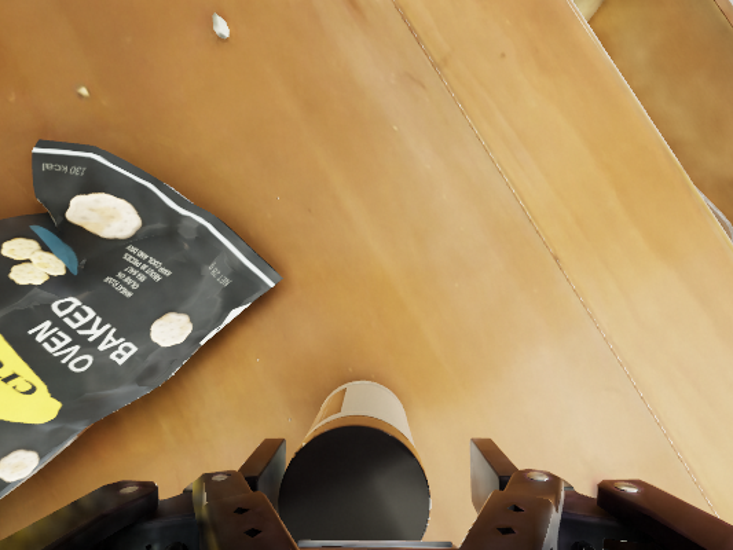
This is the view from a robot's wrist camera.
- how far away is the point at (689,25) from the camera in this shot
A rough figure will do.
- approx. 39 centimeters
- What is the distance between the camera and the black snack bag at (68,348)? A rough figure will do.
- approx. 18 centimeters
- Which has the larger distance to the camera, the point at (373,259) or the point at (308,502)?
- the point at (373,259)
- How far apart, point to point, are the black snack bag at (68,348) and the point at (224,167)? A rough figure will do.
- approx. 11 centimeters
